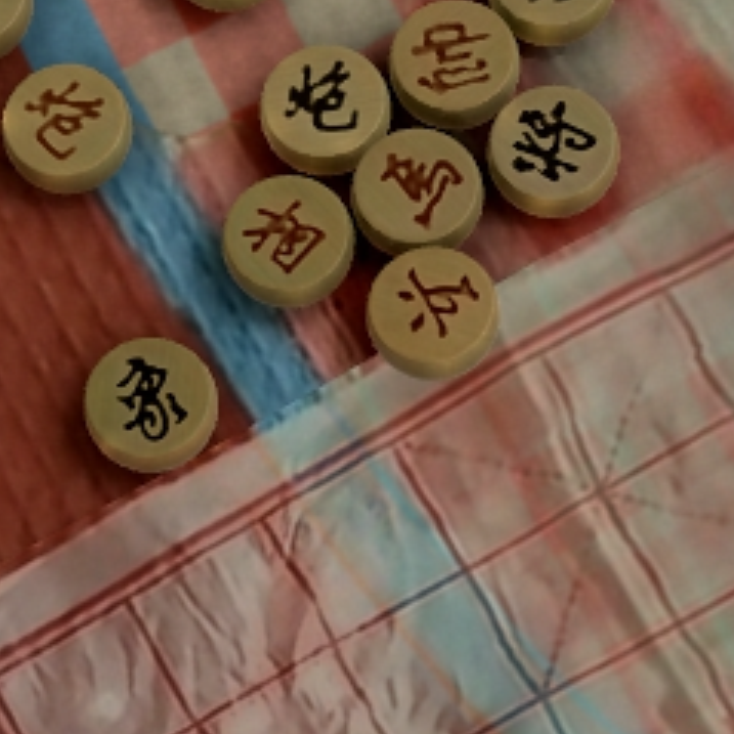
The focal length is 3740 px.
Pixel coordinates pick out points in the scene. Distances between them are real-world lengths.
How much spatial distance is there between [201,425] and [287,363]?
0.083 ft

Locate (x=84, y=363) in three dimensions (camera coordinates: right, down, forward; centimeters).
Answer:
(-5.7, -0.1, 75.0)

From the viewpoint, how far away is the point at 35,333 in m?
0.753

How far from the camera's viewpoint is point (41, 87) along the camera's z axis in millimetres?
761

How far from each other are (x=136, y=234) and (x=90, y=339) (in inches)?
0.96

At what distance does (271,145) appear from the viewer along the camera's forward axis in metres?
0.759

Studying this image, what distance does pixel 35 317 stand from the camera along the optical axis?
2.475 feet

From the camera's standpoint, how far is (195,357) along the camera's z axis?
29.05 inches

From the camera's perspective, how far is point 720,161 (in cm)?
75.8

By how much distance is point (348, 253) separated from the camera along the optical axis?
0.746 m

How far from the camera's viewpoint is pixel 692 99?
2.504 feet

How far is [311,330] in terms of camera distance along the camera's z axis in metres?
0.750

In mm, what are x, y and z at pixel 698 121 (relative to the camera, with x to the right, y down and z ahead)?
(67, -50, 761)

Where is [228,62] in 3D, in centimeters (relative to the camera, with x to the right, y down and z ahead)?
(-2.9, -6.3, 77.2)
